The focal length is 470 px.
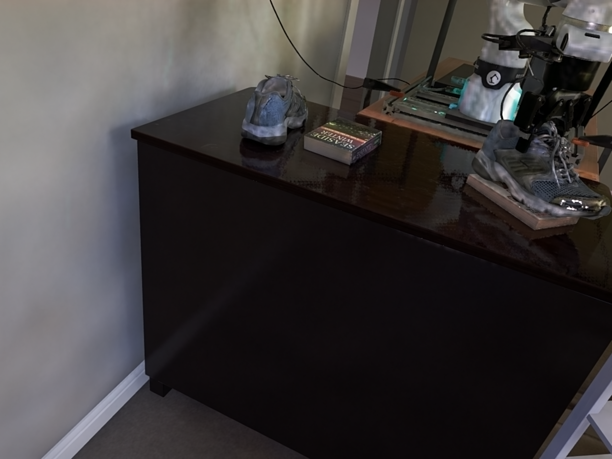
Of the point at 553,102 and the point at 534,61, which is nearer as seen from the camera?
the point at 553,102

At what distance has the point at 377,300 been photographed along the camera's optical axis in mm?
855

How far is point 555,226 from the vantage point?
2.726 ft

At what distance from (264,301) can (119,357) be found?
0.507 meters

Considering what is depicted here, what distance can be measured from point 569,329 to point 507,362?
119 mm

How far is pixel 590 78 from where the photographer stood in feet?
2.489

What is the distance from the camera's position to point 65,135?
33.40 inches

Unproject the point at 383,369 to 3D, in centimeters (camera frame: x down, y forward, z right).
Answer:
(27.1, 91.9, 15.1)

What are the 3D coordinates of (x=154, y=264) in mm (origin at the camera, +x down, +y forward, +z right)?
(78, 1065, -341)

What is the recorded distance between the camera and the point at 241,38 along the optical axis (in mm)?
1288

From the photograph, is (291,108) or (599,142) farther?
(599,142)

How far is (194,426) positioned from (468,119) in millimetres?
1077

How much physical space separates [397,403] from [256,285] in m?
0.366

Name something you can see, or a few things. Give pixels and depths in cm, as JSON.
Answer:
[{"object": "grey shoe", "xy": [535, 180], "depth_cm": 82.0}, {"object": "book", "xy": [357, 138], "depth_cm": 98.2}]

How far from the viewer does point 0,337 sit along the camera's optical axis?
854 millimetres

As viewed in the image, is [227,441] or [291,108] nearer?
[291,108]

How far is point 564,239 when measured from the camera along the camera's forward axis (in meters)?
0.793

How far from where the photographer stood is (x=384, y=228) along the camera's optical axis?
30.99 inches
